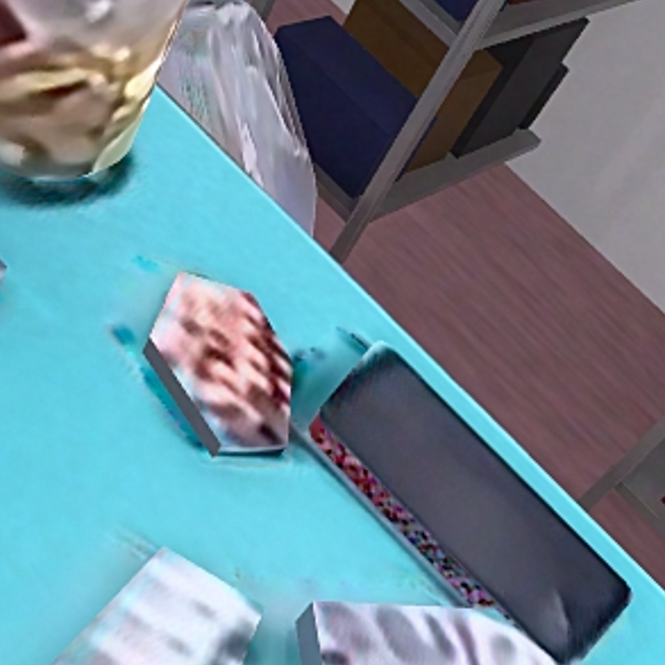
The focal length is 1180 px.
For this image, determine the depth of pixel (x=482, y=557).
0.504 meters
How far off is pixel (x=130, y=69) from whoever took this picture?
0.527 meters
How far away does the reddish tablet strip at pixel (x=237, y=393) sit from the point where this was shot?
0.508 meters
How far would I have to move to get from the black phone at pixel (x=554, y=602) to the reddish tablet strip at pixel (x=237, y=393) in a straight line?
0.164 meters
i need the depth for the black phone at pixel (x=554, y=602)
0.504 meters
